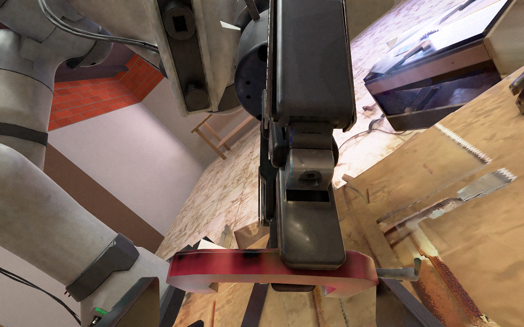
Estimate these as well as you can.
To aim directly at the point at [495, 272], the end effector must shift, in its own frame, down.
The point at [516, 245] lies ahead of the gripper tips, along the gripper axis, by 0.044 meters.
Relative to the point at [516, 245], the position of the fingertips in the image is lower.
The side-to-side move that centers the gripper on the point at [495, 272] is 0.142 meters to the right.
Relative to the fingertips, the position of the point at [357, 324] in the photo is lower.
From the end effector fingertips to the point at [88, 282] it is 0.439 meters.
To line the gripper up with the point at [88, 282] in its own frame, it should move 0.291 meters to the left and 0.164 meters down.
